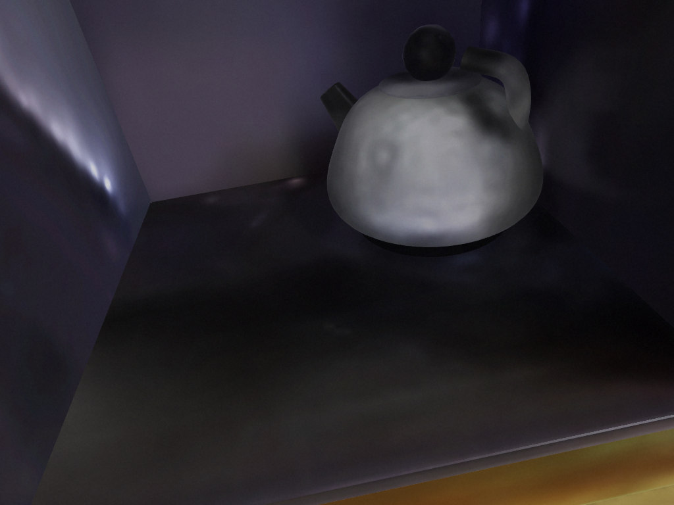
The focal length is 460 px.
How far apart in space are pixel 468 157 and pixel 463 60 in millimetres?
53

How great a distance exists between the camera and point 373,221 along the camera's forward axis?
10.02 inches

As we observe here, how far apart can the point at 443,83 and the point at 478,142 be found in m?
0.042

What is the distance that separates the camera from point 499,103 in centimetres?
24.4

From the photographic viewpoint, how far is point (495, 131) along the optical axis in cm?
23.6

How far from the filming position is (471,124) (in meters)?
0.233

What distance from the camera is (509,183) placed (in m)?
0.241

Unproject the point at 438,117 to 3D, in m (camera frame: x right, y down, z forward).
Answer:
(0.052, -0.069, 0.235)

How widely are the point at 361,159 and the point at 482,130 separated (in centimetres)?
6.4

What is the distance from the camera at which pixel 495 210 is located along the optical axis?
0.241 metres

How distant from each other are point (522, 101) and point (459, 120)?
36mm

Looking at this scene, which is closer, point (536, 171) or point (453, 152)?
point (453, 152)

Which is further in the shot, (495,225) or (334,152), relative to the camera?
(334,152)

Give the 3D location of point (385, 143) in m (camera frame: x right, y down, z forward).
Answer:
(0.025, -0.057, 0.242)

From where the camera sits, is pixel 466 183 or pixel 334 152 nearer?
pixel 466 183

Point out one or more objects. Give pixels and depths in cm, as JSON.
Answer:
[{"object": "silver kettle", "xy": [485, 146], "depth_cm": 23.4}]

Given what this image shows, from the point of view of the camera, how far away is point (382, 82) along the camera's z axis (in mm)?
271

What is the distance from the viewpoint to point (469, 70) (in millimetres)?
243
